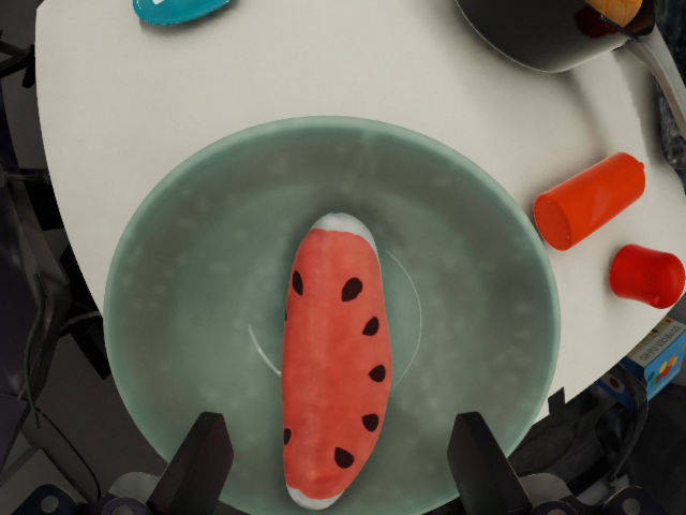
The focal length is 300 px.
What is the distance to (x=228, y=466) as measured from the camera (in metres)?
0.072

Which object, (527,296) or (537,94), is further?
(537,94)

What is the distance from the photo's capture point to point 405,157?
0.080 metres

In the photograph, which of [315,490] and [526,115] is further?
[526,115]

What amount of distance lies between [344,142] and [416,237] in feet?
0.213

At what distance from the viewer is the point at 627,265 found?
14.8 centimetres

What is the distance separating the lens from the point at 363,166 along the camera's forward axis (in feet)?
0.297

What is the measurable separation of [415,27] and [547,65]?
8.5 cm

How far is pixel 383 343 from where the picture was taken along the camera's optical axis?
13.0 centimetres

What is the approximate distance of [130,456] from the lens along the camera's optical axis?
1.157m

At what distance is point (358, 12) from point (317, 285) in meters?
0.163

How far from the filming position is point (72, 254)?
740mm

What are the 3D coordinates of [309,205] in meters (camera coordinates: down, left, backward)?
(-0.022, 0.014, -0.127)

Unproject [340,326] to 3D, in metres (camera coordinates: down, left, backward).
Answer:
(0.028, 0.001, -0.118)

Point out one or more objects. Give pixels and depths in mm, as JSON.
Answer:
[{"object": "watermelon slice toy", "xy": [324, 428], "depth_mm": 110}, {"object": "orange red squeeze bottle", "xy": [601, 192], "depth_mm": 127}, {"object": "red toy vegetable", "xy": [639, 276], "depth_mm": 136}]

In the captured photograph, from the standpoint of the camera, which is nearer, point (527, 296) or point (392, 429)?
point (527, 296)

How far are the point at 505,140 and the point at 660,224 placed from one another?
19.5 cm

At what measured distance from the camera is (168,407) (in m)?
0.105
